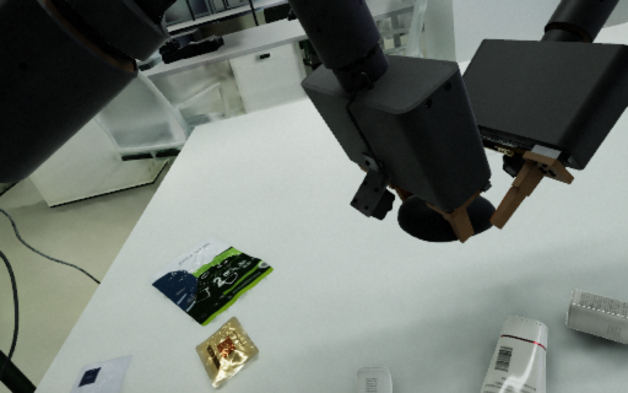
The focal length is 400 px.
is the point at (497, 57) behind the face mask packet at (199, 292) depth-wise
Nope.
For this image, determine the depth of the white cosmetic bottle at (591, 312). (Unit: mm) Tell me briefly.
Roughly 346 mm.
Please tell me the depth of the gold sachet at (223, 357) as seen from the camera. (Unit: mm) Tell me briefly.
Roughly 427 mm.
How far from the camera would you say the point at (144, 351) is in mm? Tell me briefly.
It's 472 mm away.
